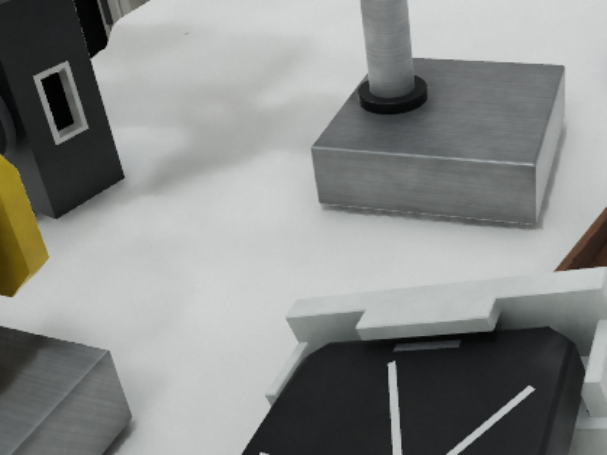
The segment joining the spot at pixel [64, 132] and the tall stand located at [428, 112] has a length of 139 mm.
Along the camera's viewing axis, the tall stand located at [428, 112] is 317 mm out.
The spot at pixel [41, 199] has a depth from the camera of 342 mm.
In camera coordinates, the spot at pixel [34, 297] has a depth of 305 mm.
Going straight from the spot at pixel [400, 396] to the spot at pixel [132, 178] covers 237 mm.
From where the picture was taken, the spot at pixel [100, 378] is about 231 mm away.
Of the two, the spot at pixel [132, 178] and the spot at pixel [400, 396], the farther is the spot at pixel [132, 178].
